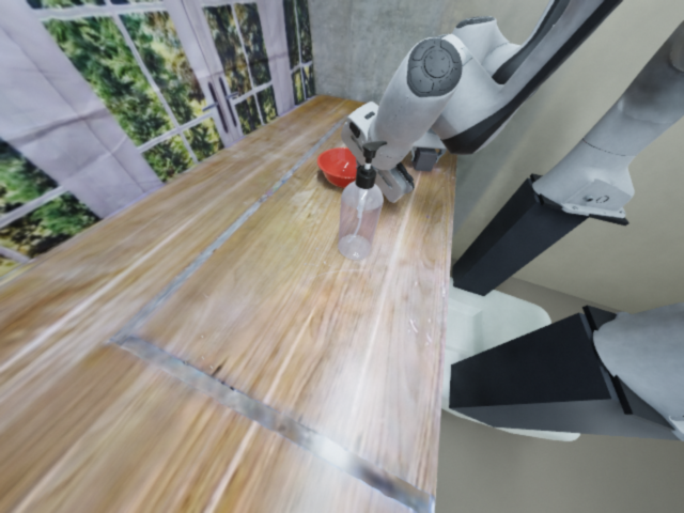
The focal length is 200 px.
In this image, the depth of the dark grey block seen at (431, 154) is roughly 60.6 centimeters.
The segment joining the dark grey block seen at (431, 154) and the clear dispenser bottle seen at (366, 215) has a length of 43.5 centimeters.
The distance from the camera to the clear dispenser bottle seen at (366, 215) comes out to 32.2 centimeters.
In the depth comparison of the spot at pixel (103, 283) and the spot at pixel (648, 66), the closer one is the spot at pixel (103, 283).
The camera is separated from the spot at pixel (142, 495) by 21.2 centimeters.
